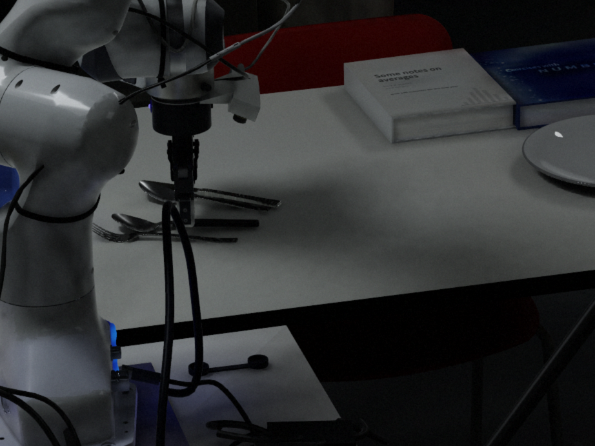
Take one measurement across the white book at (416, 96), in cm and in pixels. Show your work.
True size ~ 20.4 cm
Opposite edges: (358, 104), (500, 86)
Size in pixels = sqrt((500 - 358)**2 + (104 - 86)**2) = 143 px
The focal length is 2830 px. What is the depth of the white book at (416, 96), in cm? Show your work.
Depth = focal length * true size / size in pixels = 2830 * 20.4 / 143 = 403.7 cm
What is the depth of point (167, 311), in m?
2.879
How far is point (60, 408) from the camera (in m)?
2.857
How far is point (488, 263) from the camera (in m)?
3.509
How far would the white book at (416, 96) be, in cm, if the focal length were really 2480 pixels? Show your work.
Depth = focal length * true size / size in pixels = 2480 * 20.4 / 143 = 353.8 cm
